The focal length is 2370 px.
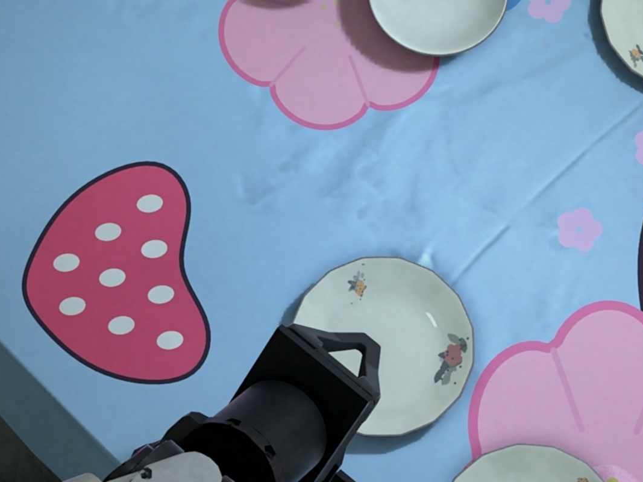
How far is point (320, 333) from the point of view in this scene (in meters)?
1.35

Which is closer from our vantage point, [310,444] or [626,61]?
[310,444]

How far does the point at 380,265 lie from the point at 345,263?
0.02 meters

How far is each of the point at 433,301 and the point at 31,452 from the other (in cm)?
57.0

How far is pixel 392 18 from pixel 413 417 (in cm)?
26.1

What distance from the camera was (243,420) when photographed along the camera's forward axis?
4.140 ft

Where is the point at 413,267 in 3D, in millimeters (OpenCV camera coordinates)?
(57, 16, 1475)

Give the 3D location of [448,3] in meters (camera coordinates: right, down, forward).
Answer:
(0.082, -0.154, 1.536)

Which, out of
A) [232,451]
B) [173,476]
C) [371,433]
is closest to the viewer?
[173,476]

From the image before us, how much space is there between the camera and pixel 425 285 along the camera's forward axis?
4.846ft

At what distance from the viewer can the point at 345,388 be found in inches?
50.75

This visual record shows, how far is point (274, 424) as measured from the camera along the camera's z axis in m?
1.27

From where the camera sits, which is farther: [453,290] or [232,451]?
[453,290]

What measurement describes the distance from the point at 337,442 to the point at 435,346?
188 millimetres

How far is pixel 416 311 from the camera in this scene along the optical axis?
4.860ft

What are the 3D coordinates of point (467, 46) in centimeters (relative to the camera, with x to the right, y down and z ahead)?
(9.3, -12.4, 150.4)

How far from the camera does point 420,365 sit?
1473mm

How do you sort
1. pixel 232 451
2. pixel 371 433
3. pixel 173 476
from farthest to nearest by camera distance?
pixel 371 433 → pixel 232 451 → pixel 173 476

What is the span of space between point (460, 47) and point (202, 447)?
1.221 feet

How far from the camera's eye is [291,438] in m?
1.27

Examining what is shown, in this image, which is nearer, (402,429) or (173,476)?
(173,476)

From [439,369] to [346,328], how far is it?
0.208 ft

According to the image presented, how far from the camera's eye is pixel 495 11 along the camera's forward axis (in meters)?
1.52
